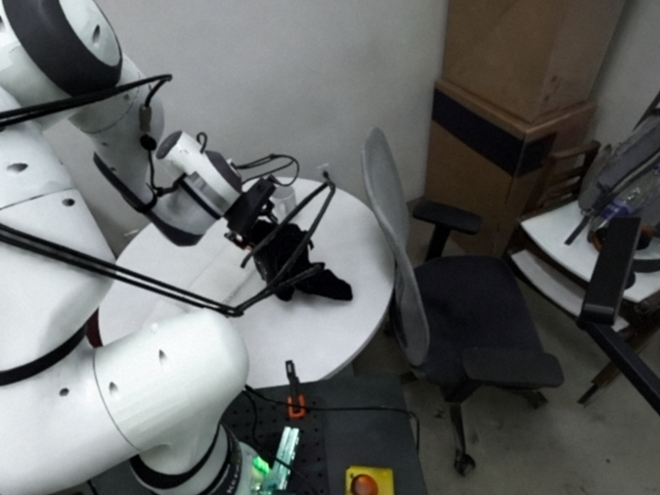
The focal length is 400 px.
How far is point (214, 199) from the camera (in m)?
0.722
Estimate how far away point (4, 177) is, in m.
0.295
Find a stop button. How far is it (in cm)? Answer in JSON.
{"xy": [363, 490], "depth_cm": 58.2}
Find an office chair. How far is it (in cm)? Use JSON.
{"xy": [448, 348], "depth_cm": 125.9}
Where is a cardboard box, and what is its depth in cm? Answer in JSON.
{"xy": [541, 1], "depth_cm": 124.7}
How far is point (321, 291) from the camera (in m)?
1.046
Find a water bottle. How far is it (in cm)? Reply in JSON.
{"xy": [644, 186], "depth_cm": 123.2}
